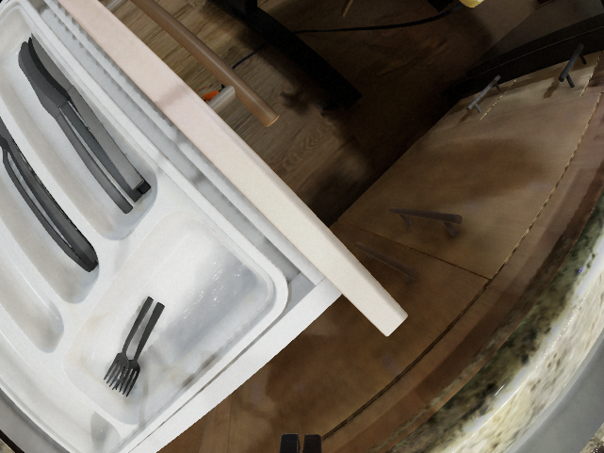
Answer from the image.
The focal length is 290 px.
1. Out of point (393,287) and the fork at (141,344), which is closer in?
the fork at (141,344)
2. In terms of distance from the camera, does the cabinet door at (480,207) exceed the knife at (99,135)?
yes
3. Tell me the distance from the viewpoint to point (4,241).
17.7 centimeters
